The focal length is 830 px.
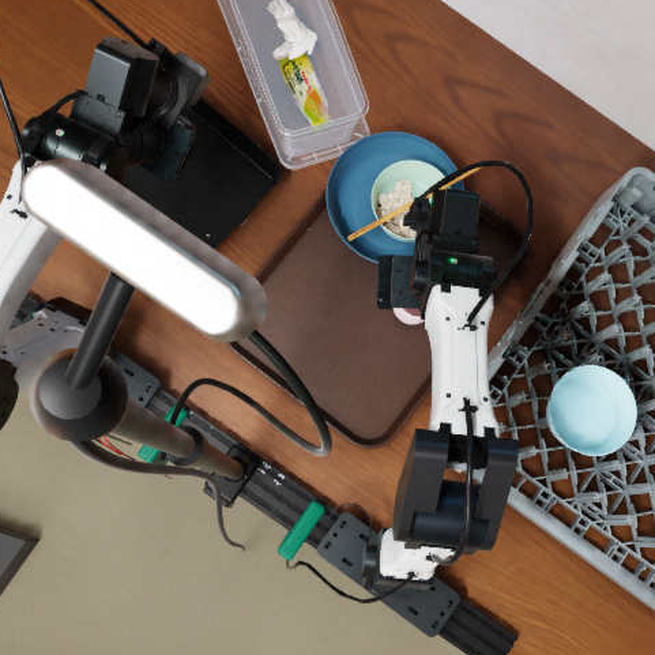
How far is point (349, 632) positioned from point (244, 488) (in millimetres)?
851

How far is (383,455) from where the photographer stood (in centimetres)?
117.9

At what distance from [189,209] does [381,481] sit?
48.2 centimetres

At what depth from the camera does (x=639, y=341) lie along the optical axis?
4.064 feet

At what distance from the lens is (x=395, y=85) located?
130.9 centimetres

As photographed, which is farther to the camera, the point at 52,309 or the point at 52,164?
the point at 52,309

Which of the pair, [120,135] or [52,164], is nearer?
[52,164]

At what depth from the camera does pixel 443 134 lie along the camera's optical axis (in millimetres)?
1295

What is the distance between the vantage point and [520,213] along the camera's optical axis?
127.4cm

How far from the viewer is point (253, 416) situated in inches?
46.51

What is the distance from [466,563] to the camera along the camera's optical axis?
3.774ft

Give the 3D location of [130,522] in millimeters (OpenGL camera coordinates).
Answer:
(-442, -437, -1867)

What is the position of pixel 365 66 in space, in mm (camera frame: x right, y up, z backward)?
(60, 397, -1313)

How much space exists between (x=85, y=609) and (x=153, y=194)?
1.034 meters

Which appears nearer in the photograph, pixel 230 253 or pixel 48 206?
pixel 48 206

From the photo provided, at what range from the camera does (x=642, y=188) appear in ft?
4.004

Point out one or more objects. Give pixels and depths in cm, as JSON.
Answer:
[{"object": "yellow green snack wrapper", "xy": [307, 85], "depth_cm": 128.4}, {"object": "crumpled white tissue", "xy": [298, 37], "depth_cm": 126.8}, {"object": "light green bowl", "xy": [418, 170], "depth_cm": 123.8}, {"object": "light blue bowl", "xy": [598, 425], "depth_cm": 110.7}]

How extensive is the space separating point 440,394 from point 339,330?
467mm
